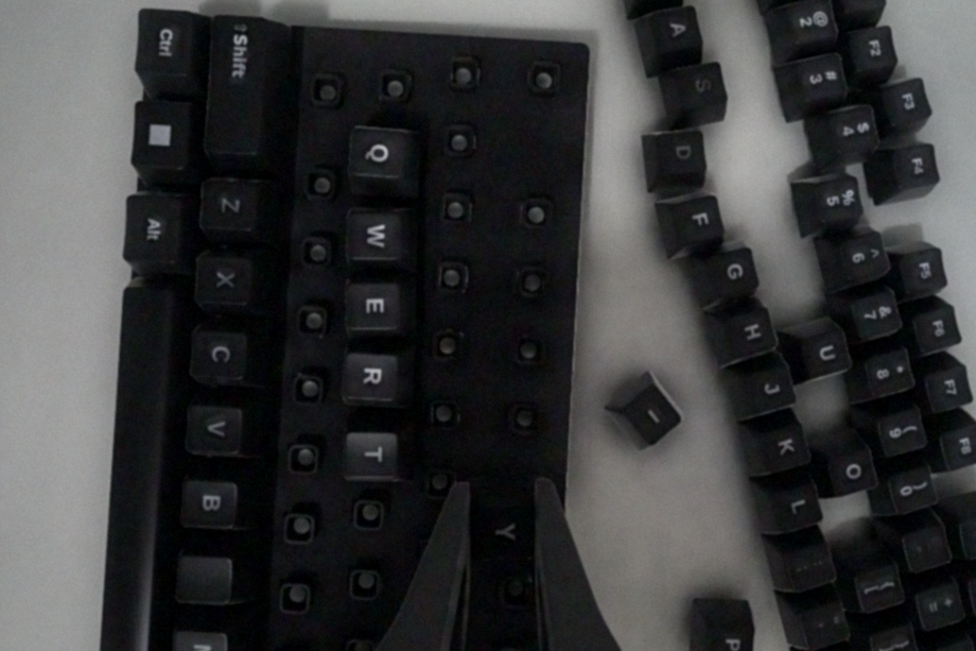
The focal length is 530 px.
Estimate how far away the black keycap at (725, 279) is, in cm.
15.8
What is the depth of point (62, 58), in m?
0.16
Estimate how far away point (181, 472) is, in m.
0.14
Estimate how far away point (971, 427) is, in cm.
16.4
